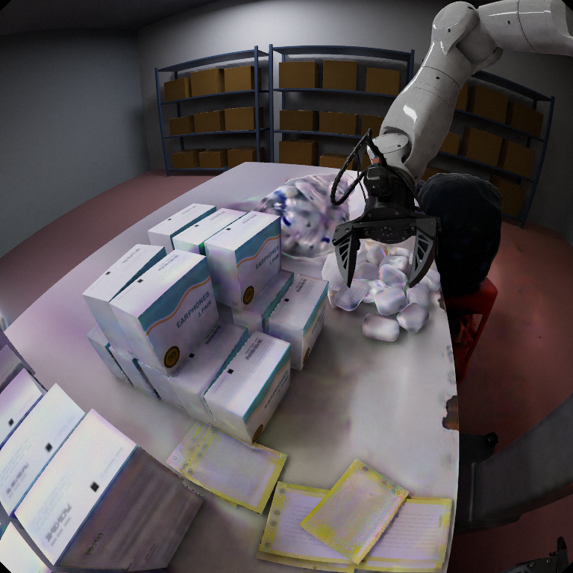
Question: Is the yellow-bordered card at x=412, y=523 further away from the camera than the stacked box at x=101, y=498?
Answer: Yes.

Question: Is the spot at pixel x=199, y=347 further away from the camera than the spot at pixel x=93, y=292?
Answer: Yes.

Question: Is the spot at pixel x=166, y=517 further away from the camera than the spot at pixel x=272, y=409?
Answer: No.

